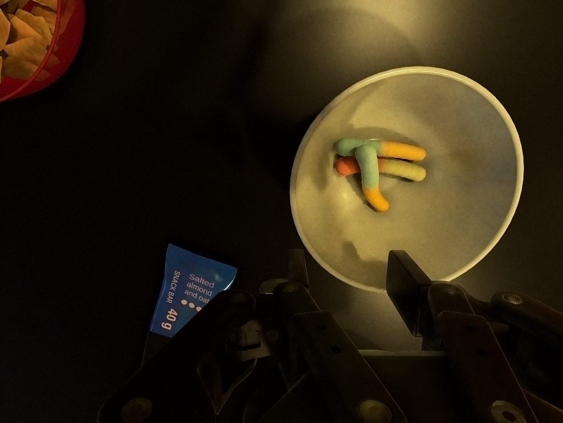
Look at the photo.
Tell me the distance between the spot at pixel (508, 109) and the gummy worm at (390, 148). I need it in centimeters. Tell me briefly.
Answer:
Roughly 9.0 centimetres in a straight line.
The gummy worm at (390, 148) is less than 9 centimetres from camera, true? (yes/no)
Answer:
no
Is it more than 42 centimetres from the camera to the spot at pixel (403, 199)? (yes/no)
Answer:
no
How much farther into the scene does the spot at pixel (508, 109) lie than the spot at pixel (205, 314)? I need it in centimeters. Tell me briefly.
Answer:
Looks like 11.7 centimetres.
